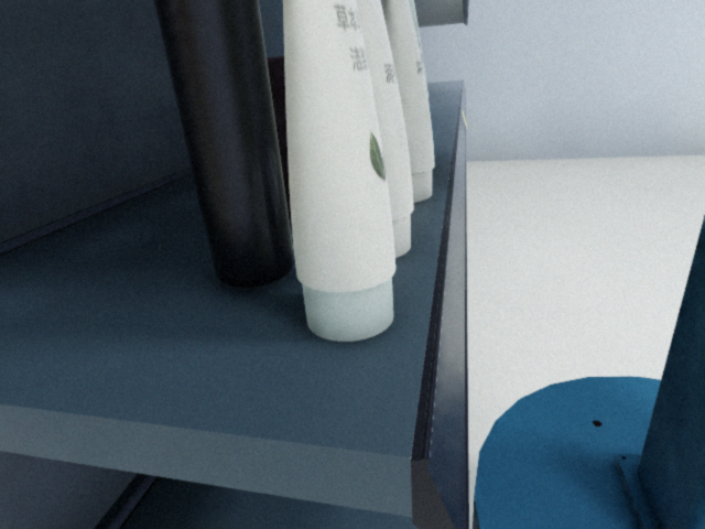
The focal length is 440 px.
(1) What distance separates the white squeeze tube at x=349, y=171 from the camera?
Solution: 0.149 m
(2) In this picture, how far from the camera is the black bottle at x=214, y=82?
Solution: 0.186 m
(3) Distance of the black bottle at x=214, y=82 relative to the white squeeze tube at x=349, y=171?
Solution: 0.082 m
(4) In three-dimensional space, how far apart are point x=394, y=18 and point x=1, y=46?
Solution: 0.294 m
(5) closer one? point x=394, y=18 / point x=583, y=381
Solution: Point x=394, y=18
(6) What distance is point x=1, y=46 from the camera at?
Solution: 0.331 m
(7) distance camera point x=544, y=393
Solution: 0.741 m
